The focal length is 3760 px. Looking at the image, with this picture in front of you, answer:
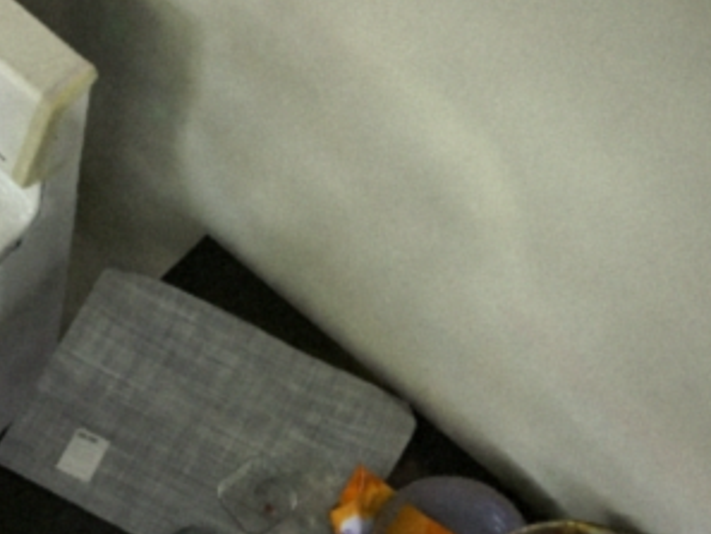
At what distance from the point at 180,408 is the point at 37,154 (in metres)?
0.439

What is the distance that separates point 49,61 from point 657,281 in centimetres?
79.6

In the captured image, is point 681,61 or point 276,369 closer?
point 681,61

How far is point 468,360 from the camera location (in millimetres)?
4602

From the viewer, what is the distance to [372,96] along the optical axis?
432.7 centimetres

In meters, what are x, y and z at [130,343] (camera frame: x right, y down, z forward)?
(-0.286, 0.097, 4.772)

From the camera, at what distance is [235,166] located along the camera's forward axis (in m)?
4.696

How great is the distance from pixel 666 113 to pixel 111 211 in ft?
4.333

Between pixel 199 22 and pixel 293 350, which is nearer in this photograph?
pixel 199 22

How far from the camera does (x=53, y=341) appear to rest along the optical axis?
5061 millimetres

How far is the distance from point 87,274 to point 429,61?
118.9 centimetres

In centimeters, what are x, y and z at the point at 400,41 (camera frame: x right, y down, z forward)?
(5.1, -25.1, 419.6)

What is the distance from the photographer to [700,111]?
385.9cm

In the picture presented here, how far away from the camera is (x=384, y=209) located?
449.2cm

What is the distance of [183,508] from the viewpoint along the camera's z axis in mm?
4677

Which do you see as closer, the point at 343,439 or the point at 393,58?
the point at 393,58

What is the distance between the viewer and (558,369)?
4.452 meters
